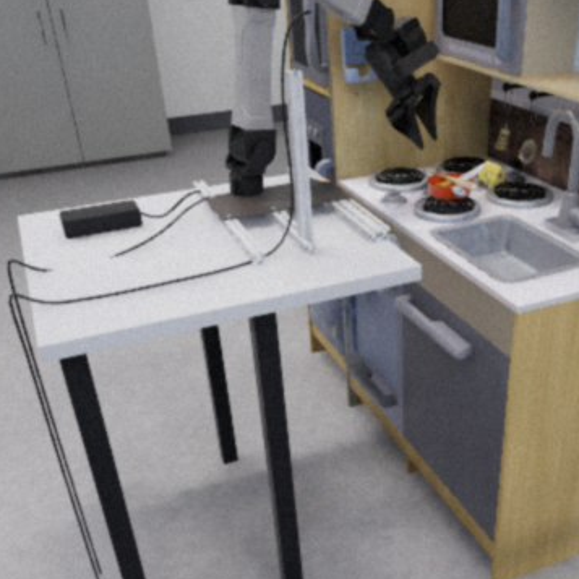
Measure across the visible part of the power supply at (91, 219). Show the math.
Actual size ≈ 13.1 cm
Edge pixels: (61, 225), (140, 212)
Apparent size = √((140 - 61)² + (225 - 212)²) = 80 px
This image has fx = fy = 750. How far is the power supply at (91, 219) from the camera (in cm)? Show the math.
Depth = focal length × actual size / apparent size = 750 × 13.1 / 80 = 122.8 cm
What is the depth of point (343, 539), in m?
1.557
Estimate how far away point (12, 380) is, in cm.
211.7
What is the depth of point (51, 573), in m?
1.495
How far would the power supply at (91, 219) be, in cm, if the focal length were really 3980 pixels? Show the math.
Depth = focal length × actual size / apparent size = 3980 × 13.1 / 80 = 651.7 cm
